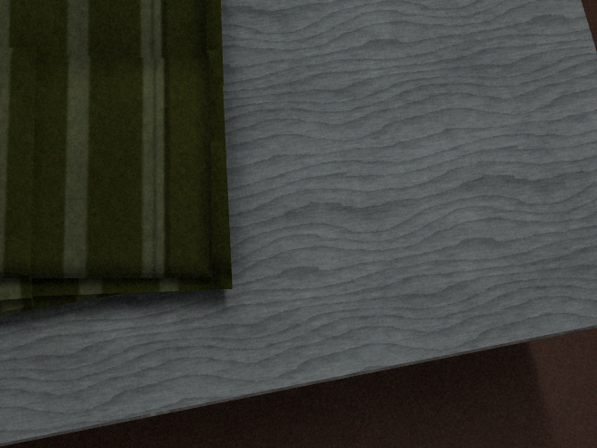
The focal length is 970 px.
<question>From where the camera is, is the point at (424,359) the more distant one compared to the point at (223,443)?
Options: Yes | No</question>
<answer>No</answer>
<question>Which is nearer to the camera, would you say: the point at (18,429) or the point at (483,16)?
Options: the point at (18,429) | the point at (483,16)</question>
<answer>the point at (18,429)</answer>
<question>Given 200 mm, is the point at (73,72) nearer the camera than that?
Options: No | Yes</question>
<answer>No</answer>
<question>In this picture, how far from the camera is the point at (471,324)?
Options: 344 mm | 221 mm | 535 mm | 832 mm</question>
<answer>344 mm</answer>
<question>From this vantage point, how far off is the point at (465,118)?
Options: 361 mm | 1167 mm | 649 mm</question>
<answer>361 mm</answer>
